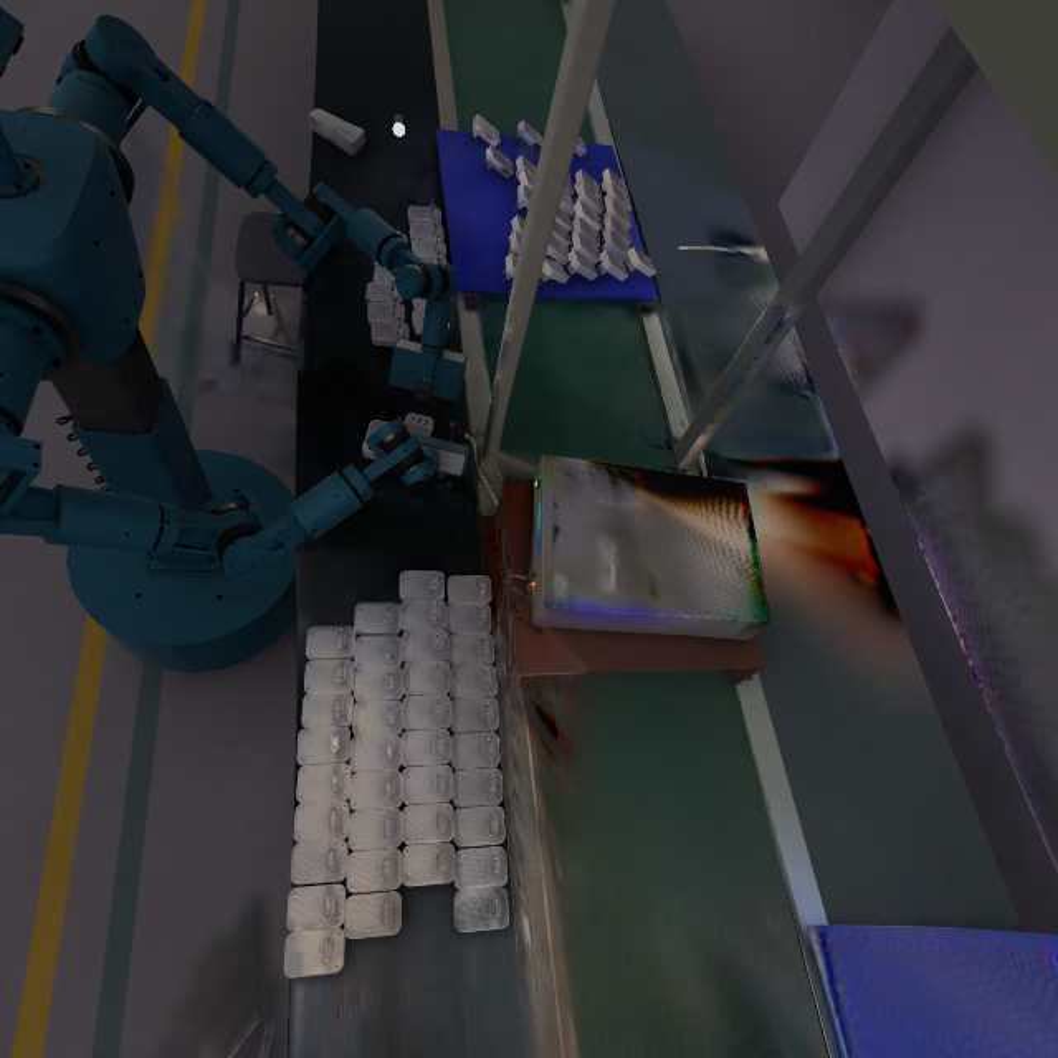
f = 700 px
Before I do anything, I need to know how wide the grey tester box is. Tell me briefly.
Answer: roughly 1.4 ft
